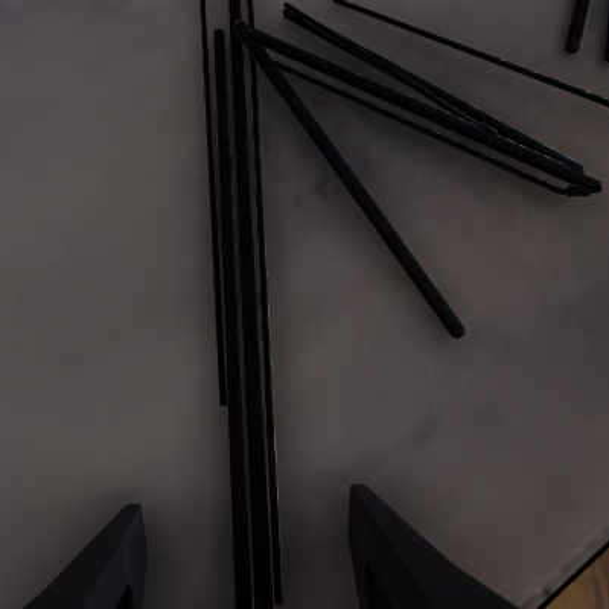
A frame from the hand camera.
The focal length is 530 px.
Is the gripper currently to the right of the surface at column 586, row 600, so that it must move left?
no
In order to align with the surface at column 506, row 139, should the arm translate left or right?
right
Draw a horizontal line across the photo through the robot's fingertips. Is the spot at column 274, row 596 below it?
yes
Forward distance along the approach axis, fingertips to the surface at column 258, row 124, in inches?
approximately 2.6 in
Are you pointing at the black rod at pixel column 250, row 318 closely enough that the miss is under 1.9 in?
yes
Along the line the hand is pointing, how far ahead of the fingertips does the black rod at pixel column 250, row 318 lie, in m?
approximately 0.030 m
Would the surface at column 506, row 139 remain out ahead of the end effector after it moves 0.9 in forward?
yes
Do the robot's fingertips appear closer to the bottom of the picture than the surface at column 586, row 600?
no
